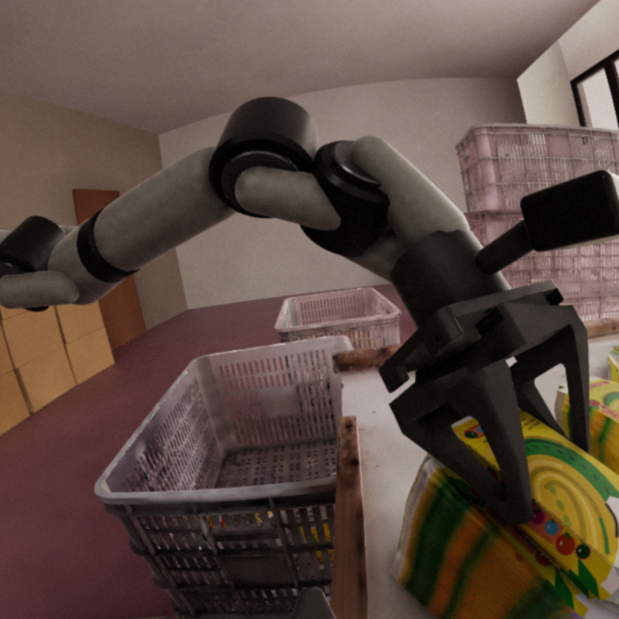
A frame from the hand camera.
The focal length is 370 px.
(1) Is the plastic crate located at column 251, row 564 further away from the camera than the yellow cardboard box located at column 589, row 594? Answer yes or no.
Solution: yes
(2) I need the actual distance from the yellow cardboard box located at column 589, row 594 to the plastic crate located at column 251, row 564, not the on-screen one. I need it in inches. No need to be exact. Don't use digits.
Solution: eighteen inches
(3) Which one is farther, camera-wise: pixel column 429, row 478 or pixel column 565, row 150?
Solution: pixel column 565, row 150
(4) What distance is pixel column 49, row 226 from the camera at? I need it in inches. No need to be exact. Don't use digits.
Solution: twelve inches
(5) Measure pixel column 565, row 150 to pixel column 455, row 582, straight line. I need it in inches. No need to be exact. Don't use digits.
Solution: fifty-two inches
